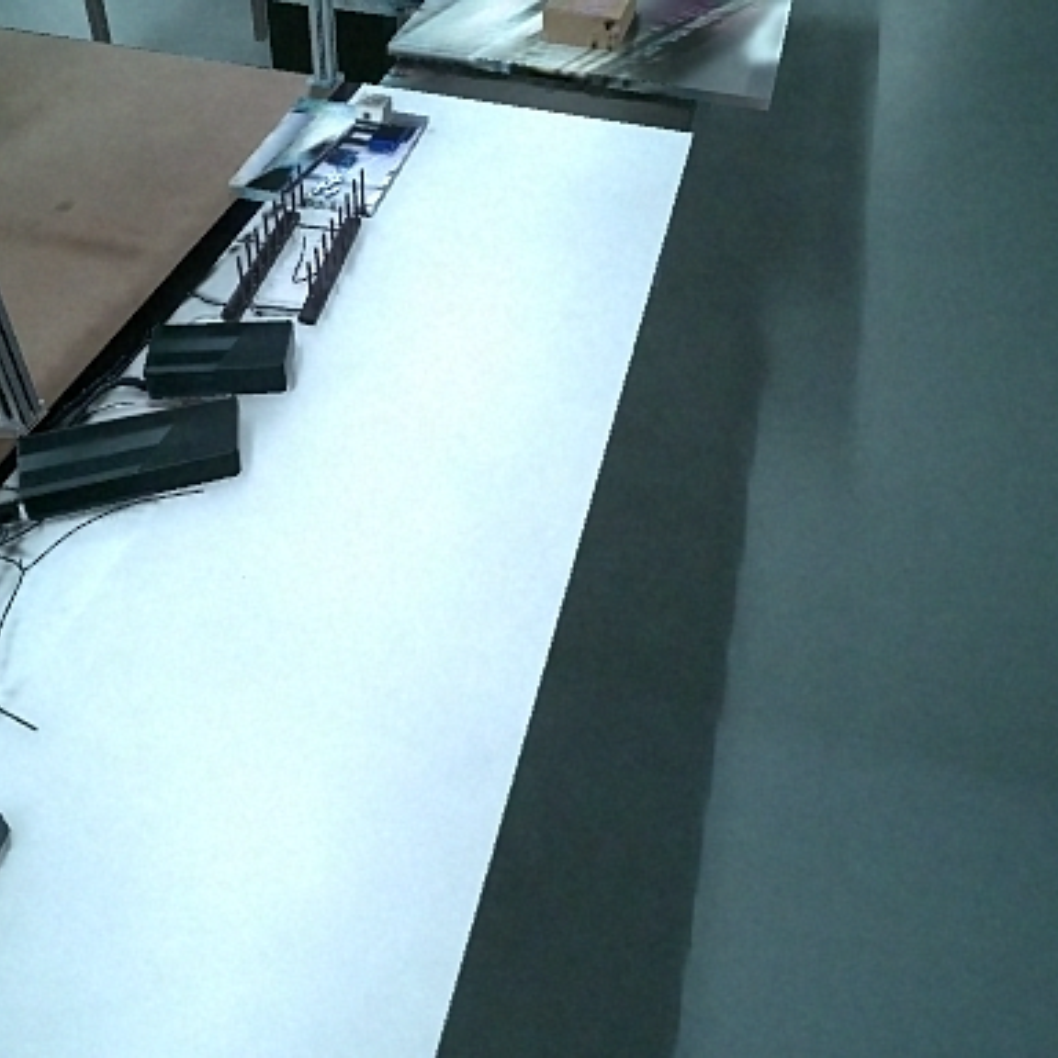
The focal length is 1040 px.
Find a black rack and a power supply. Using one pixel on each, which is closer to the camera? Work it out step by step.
Black rack: at (318, 301), depth ≈ 166.3 cm
Power supply: at (199, 433), depth ≈ 139.5 cm
Comparison: 139.5 < 166.3
Answer: power supply
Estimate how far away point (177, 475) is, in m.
1.367
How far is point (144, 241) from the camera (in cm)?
178.9
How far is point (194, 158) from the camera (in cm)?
199.6
